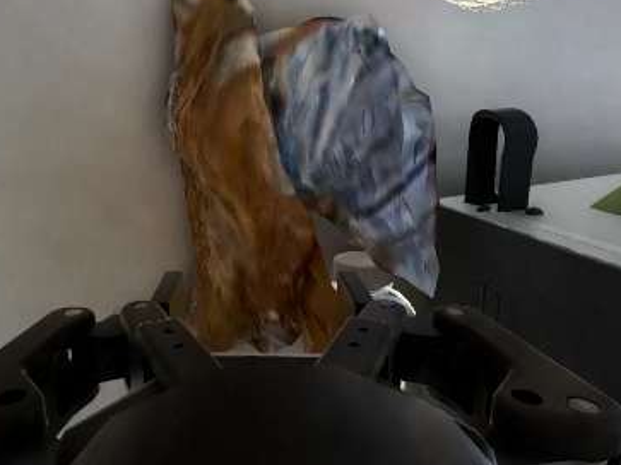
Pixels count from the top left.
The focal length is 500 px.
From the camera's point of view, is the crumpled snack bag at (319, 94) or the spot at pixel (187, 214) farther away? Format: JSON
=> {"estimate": "spot at pixel (187, 214)"}
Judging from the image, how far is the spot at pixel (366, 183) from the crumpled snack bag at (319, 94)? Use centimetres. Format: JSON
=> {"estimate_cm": 3.9}
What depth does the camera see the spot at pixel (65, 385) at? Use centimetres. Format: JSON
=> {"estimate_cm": 14.1}
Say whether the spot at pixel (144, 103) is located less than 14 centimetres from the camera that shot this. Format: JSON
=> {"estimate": false}
